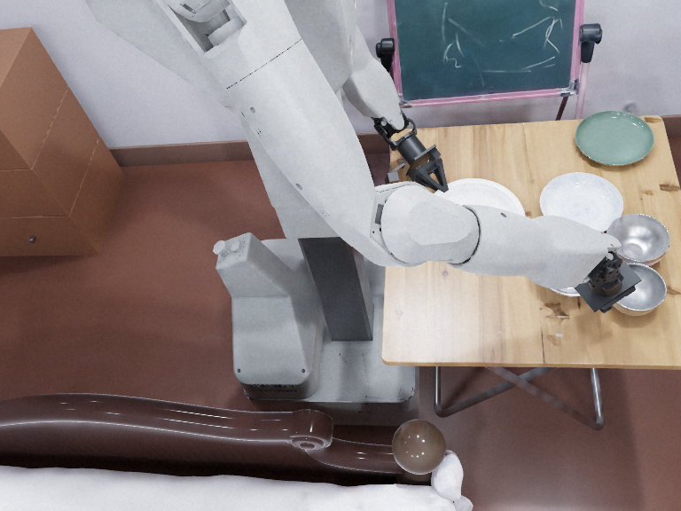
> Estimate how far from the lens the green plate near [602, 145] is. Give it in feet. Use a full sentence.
The green plate near [602, 145] lies at roughly 5 ft from the camera.
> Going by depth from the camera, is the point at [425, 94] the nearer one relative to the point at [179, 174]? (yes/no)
yes
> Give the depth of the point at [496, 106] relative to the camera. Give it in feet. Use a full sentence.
In camera coordinates, the point at [496, 106] has a depth of 8 ft.
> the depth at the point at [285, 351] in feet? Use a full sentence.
The camera is separated from the point at [285, 351] by 6 ft.
